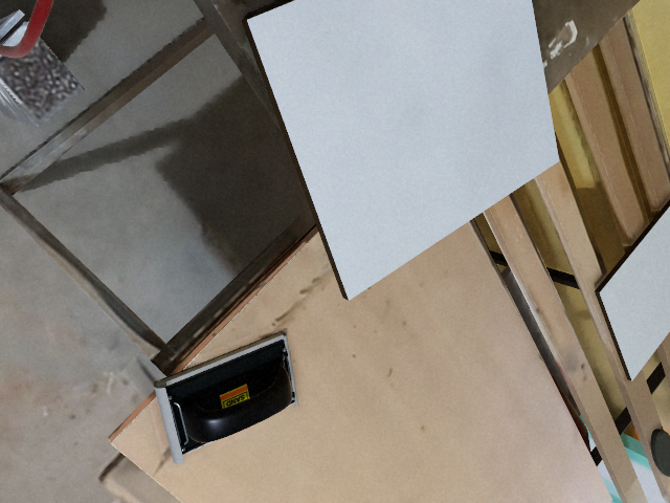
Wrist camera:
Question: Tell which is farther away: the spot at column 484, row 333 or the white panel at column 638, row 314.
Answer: white panel at column 638, row 314

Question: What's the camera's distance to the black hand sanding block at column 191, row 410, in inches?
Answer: 29.9

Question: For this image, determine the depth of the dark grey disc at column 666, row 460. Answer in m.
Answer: 1.493

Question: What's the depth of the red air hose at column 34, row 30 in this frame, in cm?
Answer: 51.5

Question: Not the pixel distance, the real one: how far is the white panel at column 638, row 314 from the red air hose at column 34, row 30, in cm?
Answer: 118.6

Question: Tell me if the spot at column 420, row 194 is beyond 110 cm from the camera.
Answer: No

